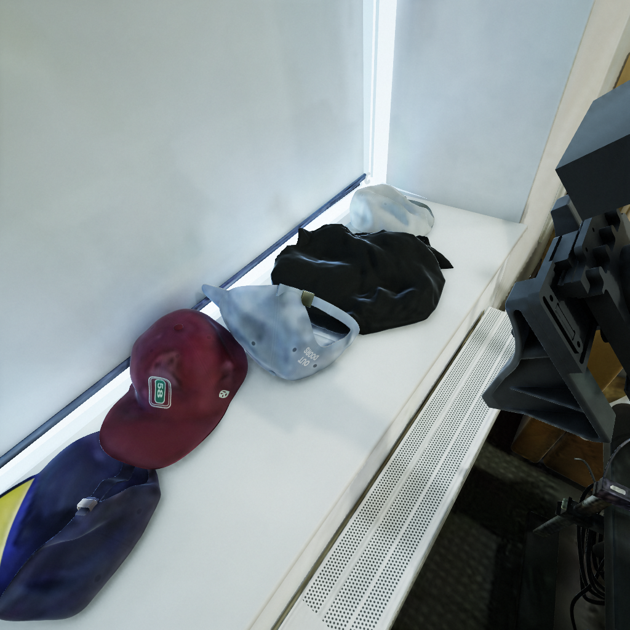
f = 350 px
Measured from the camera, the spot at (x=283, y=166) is 724 mm away.
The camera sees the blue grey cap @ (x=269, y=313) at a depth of 523 mm.
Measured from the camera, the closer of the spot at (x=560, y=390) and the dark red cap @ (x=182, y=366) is the spot at (x=560, y=390).
